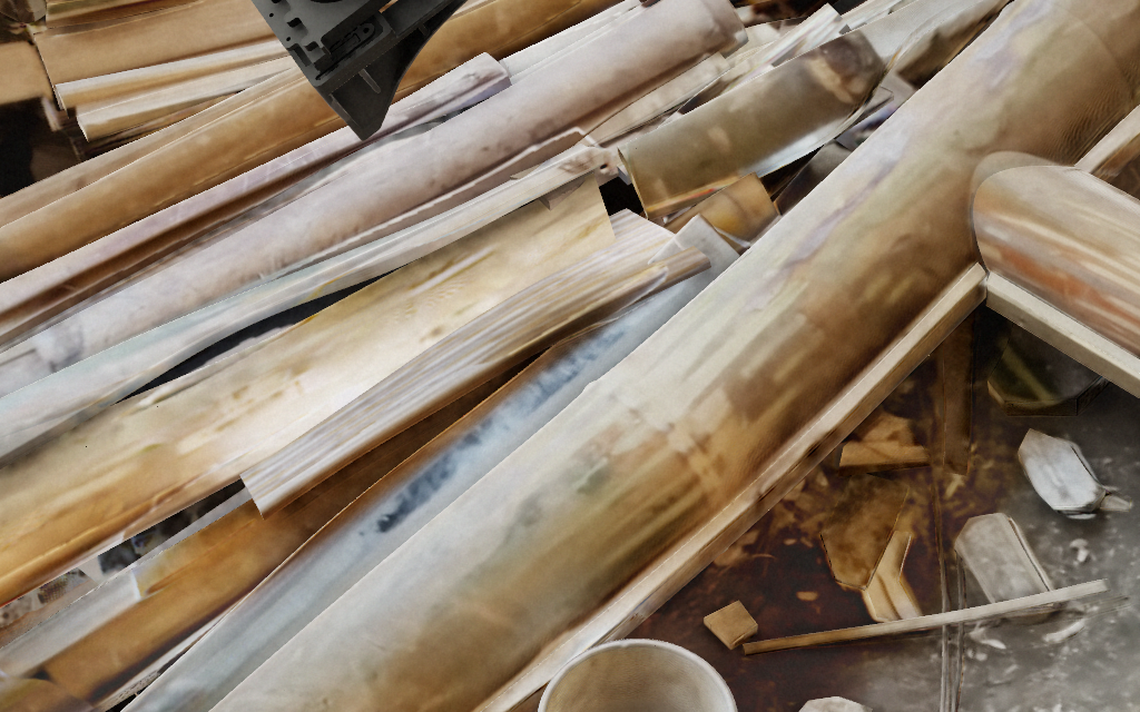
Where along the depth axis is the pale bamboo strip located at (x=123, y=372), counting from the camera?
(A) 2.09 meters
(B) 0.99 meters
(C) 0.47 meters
(A) 2.09 meters
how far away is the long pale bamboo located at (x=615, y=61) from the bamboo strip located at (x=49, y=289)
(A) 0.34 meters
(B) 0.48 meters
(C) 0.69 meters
(A) 0.34 meters
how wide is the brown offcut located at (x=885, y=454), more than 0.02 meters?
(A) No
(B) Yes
(B) Yes
